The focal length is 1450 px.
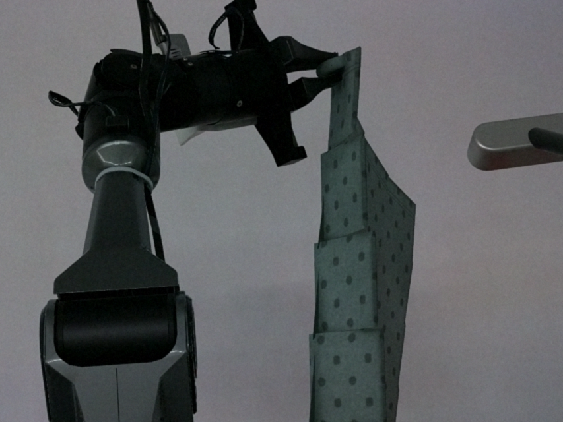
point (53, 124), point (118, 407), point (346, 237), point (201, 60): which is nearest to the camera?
point (118, 407)

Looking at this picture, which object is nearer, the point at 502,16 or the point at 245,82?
the point at 245,82

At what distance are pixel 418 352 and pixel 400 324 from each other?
0.958 ft

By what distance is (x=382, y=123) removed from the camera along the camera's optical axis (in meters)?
1.70

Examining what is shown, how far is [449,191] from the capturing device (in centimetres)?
172.8

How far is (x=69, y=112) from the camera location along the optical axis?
1.61 m

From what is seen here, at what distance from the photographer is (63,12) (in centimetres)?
159.0

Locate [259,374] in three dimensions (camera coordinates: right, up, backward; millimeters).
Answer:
(-26, -193, -1708)

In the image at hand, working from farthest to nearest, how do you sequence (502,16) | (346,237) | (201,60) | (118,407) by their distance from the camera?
(502,16) > (346,237) > (201,60) > (118,407)

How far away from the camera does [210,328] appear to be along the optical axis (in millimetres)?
1686

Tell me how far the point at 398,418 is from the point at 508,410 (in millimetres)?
142

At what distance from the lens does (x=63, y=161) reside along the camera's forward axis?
5.301 ft

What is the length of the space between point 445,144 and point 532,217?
0.15 meters

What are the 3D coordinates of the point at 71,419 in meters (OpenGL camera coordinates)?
(-0.131, -0.130, -0.903)

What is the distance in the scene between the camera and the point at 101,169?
1.03m

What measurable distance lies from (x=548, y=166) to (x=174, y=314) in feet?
3.03

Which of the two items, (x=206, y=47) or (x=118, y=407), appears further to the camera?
(x=206, y=47)

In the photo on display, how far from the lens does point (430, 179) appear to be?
172.0 cm

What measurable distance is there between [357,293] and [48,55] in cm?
55.2

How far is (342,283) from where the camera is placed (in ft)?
4.04

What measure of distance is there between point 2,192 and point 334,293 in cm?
51.8

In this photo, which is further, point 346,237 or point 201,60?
point 346,237

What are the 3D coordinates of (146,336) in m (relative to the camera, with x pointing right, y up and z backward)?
(-0.084, -0.079, -0.906)
